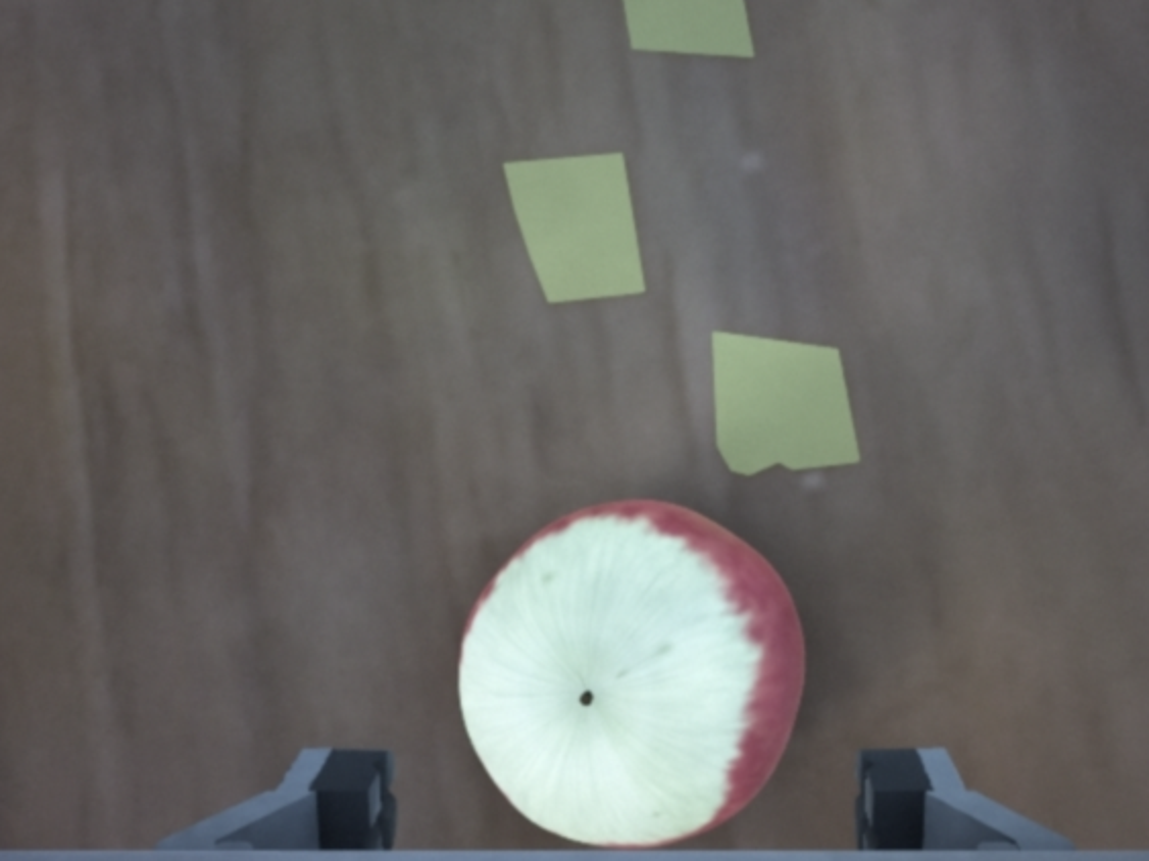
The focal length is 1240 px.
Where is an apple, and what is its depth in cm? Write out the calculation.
Location: (680, 721)
Endpoints: (509, 799), (756, 552)
Apparent span = sqrt((756 - 509)**2 + (799 - 552)**2) = 349 px
Actual span ~ 7.2 cm
Depth = focal length * actual span / apparent span = 1240 * 7.2 / 349 = 25.6 cm
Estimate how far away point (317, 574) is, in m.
0.312
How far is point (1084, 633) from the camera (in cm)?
30.9
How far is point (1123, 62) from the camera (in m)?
0.336
